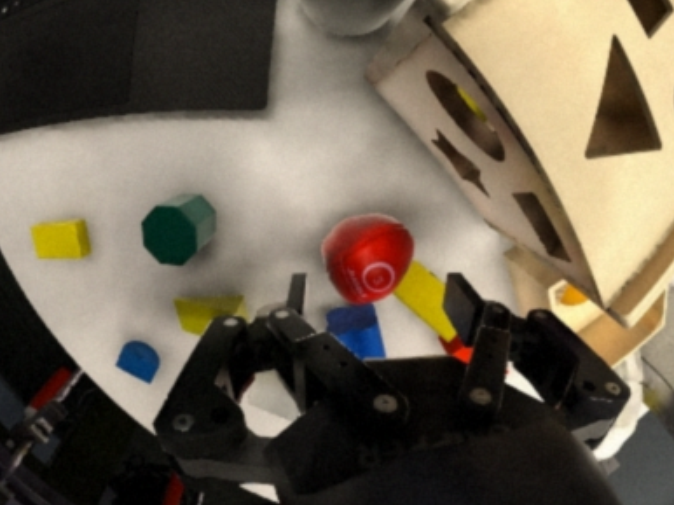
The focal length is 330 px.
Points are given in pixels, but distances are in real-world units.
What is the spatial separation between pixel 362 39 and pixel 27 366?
2038 millimetres

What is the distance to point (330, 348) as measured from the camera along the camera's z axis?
0.09m

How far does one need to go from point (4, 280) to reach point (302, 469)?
1.75 meters

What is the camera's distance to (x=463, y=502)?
0.110 ft

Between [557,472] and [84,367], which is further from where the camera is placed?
[84,367]

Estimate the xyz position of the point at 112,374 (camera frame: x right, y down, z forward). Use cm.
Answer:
(-22.8, 12.4, 27.0)

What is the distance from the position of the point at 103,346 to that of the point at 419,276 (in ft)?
0.96

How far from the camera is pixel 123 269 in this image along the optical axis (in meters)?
0.23

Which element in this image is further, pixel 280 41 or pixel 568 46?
pixel 280 41

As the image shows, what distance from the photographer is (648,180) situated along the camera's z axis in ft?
0.28

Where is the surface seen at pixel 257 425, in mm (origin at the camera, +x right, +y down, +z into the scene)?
(-78, 170, 293)

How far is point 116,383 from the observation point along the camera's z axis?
0.28m

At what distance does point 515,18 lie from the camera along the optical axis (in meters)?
0.07

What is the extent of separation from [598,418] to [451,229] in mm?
169

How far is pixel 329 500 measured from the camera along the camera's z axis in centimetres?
4.4

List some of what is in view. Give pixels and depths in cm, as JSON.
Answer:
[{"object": "red juggling ball", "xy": [374, 273], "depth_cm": 17.9}, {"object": "green octagonal block", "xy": [180, 221], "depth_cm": 17.9}, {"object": "yellow block", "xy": [53, 247], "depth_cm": 20.6}, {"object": "wooden shape sorter cube", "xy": [605, 48], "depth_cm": 7.0}]

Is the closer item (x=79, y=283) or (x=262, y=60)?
(x=262, y=60)

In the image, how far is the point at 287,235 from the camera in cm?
22.6
